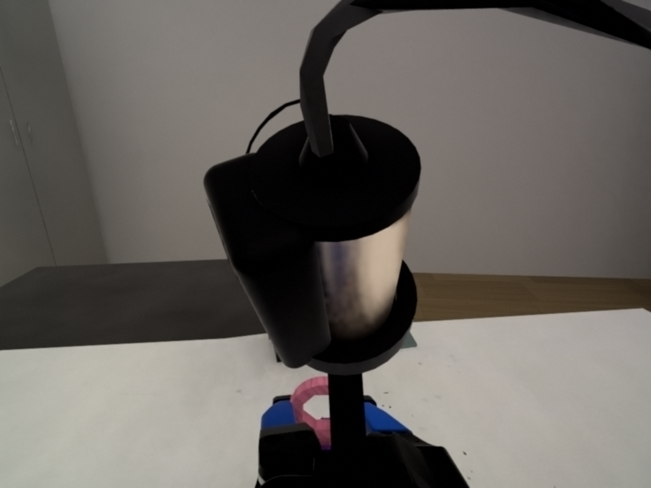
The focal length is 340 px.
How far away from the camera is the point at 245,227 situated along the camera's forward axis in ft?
0.171

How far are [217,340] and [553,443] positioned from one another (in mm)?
445

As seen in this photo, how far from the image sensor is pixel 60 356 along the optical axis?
1.616 ft

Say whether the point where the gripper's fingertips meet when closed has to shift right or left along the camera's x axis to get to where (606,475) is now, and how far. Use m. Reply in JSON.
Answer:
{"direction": "right", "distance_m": 0.264}

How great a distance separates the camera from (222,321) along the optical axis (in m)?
0.691

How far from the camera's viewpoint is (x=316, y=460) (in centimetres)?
9.4

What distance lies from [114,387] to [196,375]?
9.9 cm

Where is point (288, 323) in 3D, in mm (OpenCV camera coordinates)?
(-7, 16, 66)

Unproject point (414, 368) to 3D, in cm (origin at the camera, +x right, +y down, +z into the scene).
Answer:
(12.1, 17.1, 46.3)

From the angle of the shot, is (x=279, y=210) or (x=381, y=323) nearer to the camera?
(x=279, y=210)

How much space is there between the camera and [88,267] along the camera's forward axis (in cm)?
97.1

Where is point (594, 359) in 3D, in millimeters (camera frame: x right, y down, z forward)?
(380, 164, 479)

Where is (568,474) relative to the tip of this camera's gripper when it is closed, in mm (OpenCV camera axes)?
(229, 128, 132)

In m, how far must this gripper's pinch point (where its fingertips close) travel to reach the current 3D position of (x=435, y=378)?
0.307

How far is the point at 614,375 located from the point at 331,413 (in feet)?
1.765

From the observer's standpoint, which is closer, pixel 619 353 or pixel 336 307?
pixel 336 307

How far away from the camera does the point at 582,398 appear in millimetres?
412

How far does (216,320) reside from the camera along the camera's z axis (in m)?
0.696

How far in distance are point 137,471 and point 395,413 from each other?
10.63 inches

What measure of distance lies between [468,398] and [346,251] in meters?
0.437

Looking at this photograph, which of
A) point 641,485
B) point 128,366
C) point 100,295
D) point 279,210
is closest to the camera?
point 279,210

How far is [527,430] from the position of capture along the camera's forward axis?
0.368 m

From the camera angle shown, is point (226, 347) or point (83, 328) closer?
point (226, 347)

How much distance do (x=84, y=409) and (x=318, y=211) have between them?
0.490 metres

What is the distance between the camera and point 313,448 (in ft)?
0.353

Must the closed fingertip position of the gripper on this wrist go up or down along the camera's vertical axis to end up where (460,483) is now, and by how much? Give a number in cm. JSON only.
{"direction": "up", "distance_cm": 1.8}

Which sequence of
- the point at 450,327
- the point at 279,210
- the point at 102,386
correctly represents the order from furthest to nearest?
the point at 450,327
the point at 102,386
the point at 279,210
